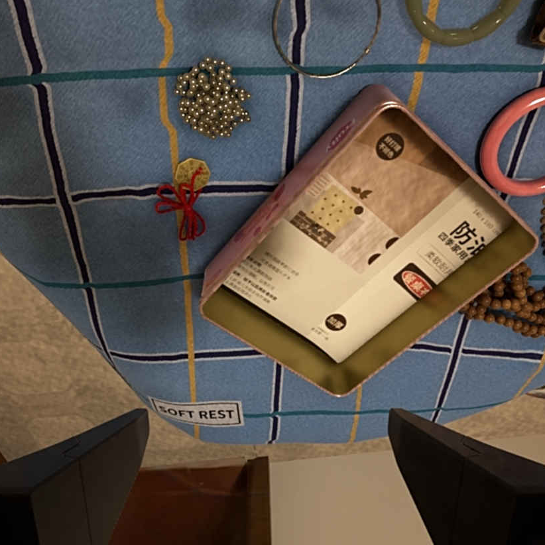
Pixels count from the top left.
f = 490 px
Of the bead chain at (226, 96) and the brown wooden bead string at (518, 289), the camera is closer to the bead chain.
The range offset of point (71, 325) beyond the pink bangle at (489, 151) is 0.92 meters.
The vector from point (83, 446) to the brown wooden bead string at (518, 289) has a length of 0.36 meters.
The red cord coin pendant at (192, 177) appears at a camera distance of 0.35 meters.
Of point (83, 446) and the pink tin box at (488, 270), the more remote from the camera is the pink tin box at (488, 270).
